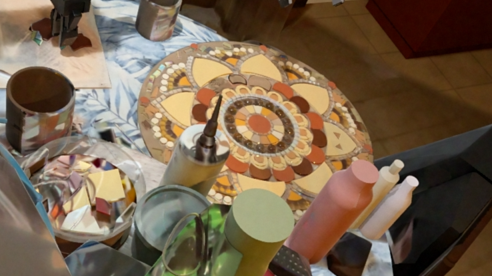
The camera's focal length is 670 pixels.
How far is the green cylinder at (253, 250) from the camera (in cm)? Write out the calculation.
Actual size ≈ 7.9 cm
Edge pixels: (224, 231), (270, 261)
Size in the image = √((270 - 224)² + (261 - 231)²) = 55 px
Distance = focal length · actual size / size in the image = 670 · 7.9 / 55 = 96.2 cm
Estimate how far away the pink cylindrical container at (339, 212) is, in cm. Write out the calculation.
Actual size ≈ 7.2 cm
Edge pixels: (316, 195), (353, 223)
Size in the image = √((353 - 316)² + (223 - 195)²) = 46 px
Distance = focal length · actual size / size in the image = 670 · 7.2 / 46 = 104.9 cm
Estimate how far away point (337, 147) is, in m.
1.345
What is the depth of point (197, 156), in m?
0.974
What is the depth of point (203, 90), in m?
1.354
